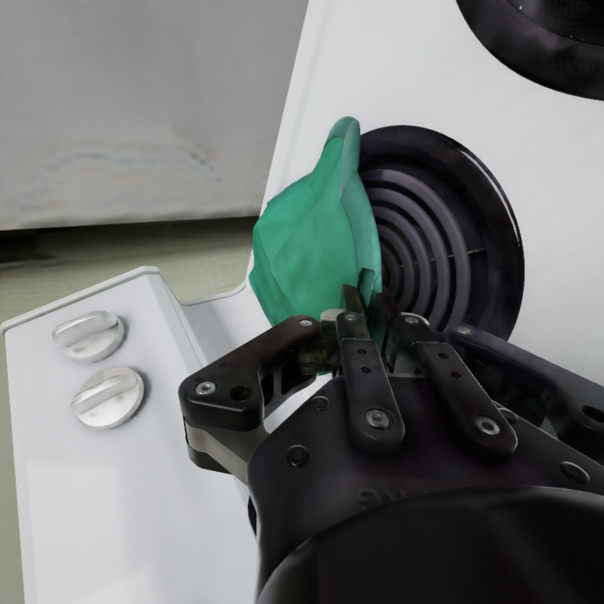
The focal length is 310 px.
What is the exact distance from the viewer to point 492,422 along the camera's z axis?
0.071 m

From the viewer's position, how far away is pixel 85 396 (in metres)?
0.216

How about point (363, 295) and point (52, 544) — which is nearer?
point (363, 295)

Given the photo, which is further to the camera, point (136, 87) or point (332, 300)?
point (136, 87)

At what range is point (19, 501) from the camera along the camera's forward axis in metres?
0.202

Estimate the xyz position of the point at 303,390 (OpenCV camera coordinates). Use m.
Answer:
(0.002, 0.096, 0.333)

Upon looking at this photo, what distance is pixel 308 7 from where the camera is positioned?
223 mm

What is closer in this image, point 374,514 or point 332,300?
point 374,514

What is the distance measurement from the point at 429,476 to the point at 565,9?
0.193m

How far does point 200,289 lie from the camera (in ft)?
1.867

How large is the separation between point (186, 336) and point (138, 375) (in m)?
0.052

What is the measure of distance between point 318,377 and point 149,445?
16.5 centimetres

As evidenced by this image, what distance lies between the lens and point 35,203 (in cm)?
40.5

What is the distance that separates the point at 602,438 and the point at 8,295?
0.629 meters

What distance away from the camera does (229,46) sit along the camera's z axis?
396mm

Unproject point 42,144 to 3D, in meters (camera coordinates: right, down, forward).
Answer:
(-0.310, -0.189, 0.367)

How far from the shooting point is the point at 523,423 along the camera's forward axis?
8.0 centimetres
